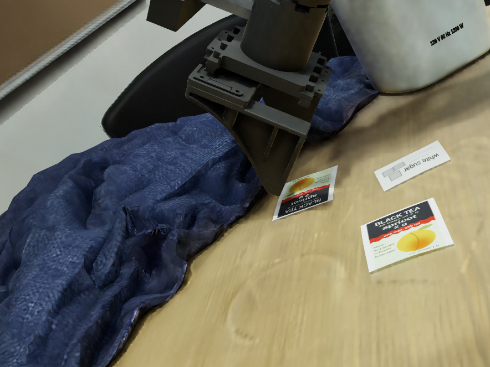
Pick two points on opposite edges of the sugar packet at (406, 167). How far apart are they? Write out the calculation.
Physical size ≈ 5.7 cm
Opposite edges: (379, 182), (444, 149)
Apparent size = sqrt((444 - 379)^2 + (182 - 149)^2) = 73 px
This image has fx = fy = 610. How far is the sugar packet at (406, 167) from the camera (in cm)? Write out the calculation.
Depth = focal length * physical size / apparent size = 610 * 5.7 / 73 = 47.6 cm
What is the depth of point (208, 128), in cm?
66.5
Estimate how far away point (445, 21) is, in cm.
59.2
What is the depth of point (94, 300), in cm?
50.8
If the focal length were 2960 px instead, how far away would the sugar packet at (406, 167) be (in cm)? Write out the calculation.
Depth = focal length * physical size / apparent size = 2960 * 5.7 / 73 = 231.1 cm
